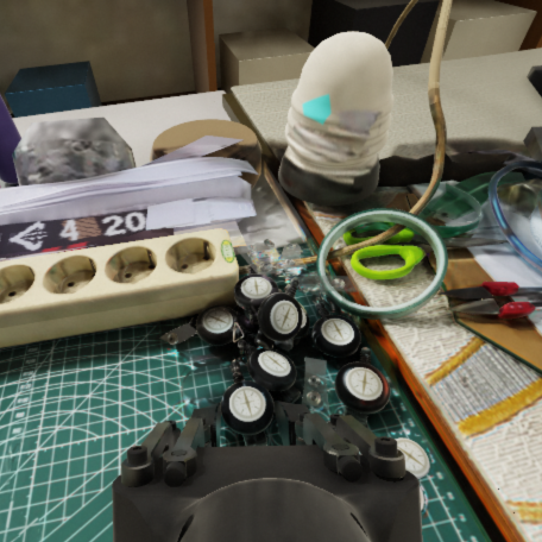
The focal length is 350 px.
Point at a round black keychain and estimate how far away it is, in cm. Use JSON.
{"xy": [243, 408], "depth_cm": 21.0}
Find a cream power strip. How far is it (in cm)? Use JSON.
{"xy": [21, 304], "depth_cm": 24.1}
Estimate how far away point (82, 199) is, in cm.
32.0
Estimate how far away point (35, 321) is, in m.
0.252
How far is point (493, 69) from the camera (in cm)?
55.1
